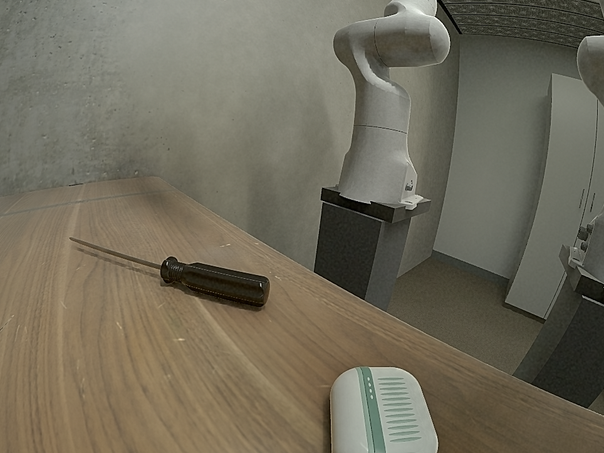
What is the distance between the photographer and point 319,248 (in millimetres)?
561

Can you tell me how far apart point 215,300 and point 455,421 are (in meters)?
0.175

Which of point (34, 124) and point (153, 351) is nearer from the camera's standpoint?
point (153, 351)

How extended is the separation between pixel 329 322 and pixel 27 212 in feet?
1.754

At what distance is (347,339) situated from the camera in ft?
0.517

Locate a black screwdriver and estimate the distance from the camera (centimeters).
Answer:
(223, 289), 17.5 centimeters

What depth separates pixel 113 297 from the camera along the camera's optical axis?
0.523 feet

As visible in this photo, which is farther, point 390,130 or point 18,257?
point 390,130

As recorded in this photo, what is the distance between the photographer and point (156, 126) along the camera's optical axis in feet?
2.054

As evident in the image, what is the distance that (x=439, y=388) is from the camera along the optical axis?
0.380 feet

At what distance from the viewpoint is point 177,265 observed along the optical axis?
0.612 ft

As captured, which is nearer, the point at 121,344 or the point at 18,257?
the point at 121,344

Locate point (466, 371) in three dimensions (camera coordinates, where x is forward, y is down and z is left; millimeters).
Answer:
(126, 92, -104)

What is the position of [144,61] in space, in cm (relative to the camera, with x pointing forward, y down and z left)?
(53.1, -45.1, 43.1)

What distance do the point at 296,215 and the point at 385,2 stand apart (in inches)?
52.07

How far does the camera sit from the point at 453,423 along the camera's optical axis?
9.1 centimetres

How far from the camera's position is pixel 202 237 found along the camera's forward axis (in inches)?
11.48

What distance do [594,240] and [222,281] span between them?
1.599 ft
